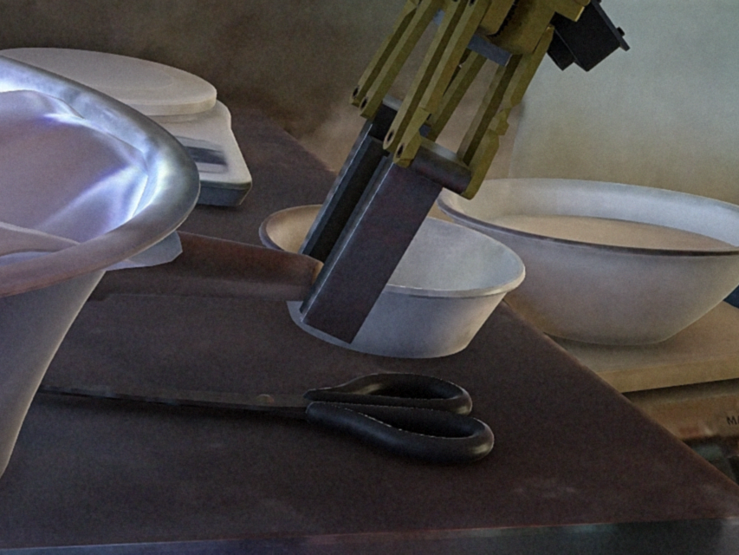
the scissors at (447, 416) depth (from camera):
72.4cm
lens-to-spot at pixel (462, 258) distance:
87.3cm
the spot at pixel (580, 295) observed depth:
102.1cm
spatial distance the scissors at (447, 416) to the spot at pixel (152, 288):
12.6cm
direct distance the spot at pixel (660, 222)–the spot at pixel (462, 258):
32.3cm
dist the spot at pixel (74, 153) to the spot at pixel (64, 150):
0.4cm
